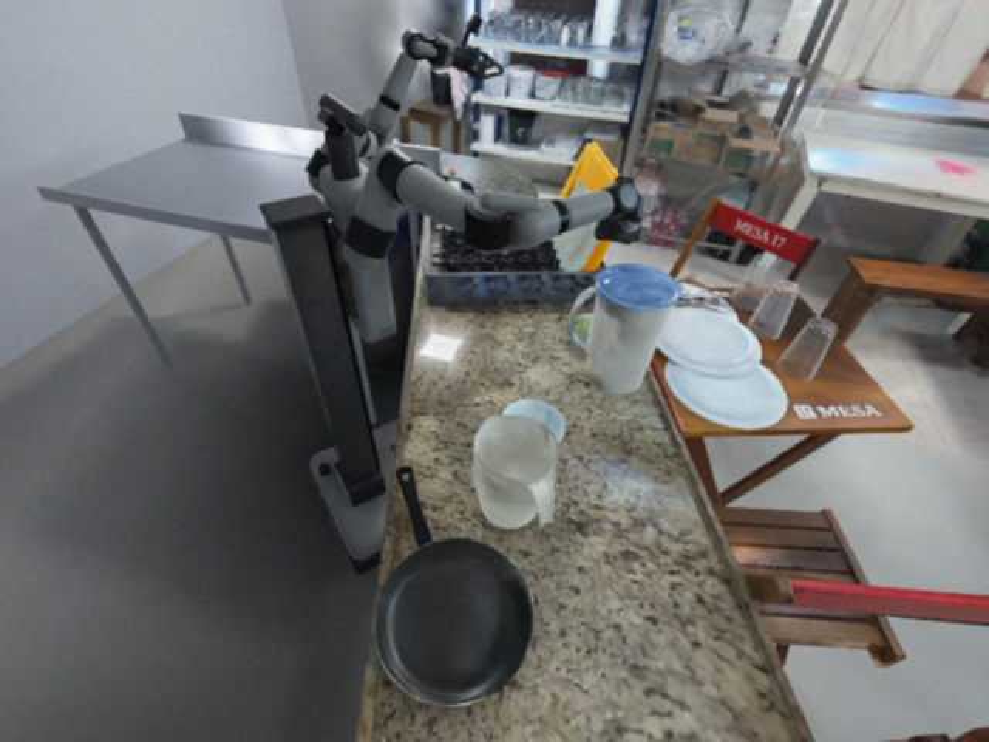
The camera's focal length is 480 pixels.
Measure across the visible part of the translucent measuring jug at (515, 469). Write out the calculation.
Actual size: about 11.8 cm
Edges: (476, 466), (551, 472)
Size in pixels = sqrt((551 - 476)^2 + (472 - 466)^2) = 75 px
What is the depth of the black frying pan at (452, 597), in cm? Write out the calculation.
Actual size: about 22.4 cm
Edges: (386, 580), (532, 602)
Size in pixels = sqrt((532 - 386)^2 + (602 - 580)^2) = 148 px
Depth = focal length * actual size / size in pixels = 480 * 22.4 / 148 = 72.6 cm
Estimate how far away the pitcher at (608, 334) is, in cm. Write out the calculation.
Actual size: about 19.6 cm
Edges: (569, 318), (653, 353)
Size in pixels = sqrt((653 - 569)^2 + (353 - 318)^2) = 91 px
Depth = focal length * actual size / size in pixels = 480 * 19.6 / 91 = 103.4 cm
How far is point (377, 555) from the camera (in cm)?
162.4
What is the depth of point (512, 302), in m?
1.324
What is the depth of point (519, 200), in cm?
81.6
